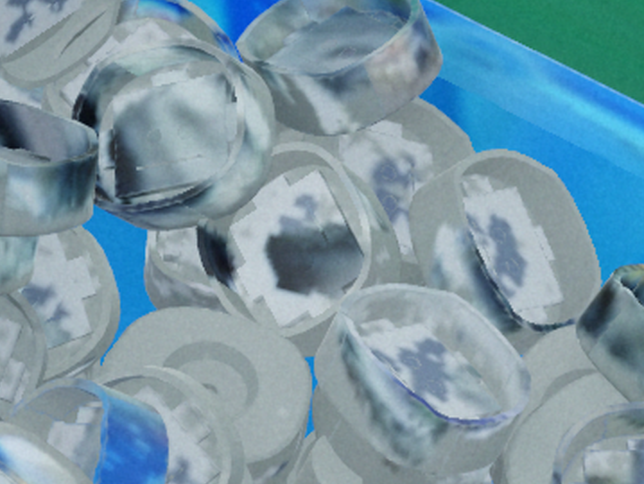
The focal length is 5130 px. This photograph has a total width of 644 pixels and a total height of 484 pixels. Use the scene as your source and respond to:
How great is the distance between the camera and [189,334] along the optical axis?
0.76 m

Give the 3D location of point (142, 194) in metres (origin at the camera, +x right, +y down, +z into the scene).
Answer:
(-0.027, -0.007, 0.781)

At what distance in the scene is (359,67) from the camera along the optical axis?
2.532 ft

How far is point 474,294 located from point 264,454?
4.6cm

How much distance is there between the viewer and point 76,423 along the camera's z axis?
72.4 cm

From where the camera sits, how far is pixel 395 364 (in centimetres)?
75.4

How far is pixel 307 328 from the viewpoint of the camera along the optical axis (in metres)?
0.76

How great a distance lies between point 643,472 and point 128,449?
0.280 ft

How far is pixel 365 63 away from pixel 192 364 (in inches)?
2.08

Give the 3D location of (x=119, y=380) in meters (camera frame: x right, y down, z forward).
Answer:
(-0.029, 0.020, 0.737)

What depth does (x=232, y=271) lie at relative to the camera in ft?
2.56

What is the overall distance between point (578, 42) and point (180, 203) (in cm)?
10.8

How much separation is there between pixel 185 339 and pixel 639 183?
0.261ft

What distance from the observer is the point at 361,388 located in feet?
2.45

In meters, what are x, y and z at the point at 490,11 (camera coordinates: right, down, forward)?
(0.028, -0.038, 0.855)

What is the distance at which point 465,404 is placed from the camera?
0.75 metres

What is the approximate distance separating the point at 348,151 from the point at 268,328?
0.04 m

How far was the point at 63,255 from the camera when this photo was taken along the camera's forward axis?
0.77 meters
